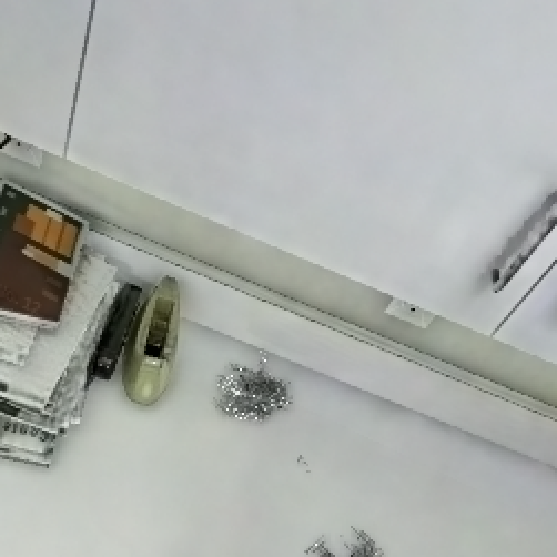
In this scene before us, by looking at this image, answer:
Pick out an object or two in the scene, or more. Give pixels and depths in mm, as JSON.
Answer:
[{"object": "booklet", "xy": [12, 274], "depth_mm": 1097}]

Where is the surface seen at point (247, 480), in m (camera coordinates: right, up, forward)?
(-0.043, -0.279, 1.143)

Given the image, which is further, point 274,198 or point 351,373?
point 351,373

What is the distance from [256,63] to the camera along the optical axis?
2.184ft

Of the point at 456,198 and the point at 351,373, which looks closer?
the point at 456,198

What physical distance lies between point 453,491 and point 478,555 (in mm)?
105

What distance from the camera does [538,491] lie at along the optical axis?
51.66 inches

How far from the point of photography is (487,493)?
1273mm

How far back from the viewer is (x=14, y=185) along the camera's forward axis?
1210 millimetres

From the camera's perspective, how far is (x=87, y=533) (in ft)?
3.319

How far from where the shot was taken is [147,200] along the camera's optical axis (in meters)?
1.197

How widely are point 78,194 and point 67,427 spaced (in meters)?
0.346

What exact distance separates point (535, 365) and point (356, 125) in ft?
2.304

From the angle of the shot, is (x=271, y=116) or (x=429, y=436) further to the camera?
(x=429, y=436)

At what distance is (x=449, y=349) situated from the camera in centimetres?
127.0

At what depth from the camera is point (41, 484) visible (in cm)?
103.5

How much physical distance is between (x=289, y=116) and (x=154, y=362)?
0.536 m

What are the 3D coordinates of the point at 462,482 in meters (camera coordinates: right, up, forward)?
(0.283, -0.313, 1.272)
